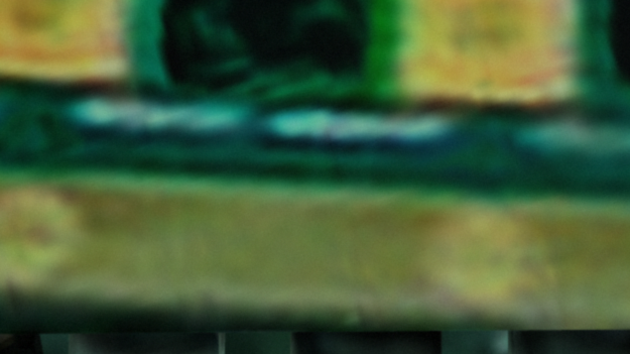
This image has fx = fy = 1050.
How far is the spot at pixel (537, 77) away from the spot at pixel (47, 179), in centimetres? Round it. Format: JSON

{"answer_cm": 5}

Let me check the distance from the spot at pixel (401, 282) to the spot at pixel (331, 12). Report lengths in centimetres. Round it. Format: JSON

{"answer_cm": 3}

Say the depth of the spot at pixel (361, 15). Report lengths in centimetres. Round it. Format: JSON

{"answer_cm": 10}

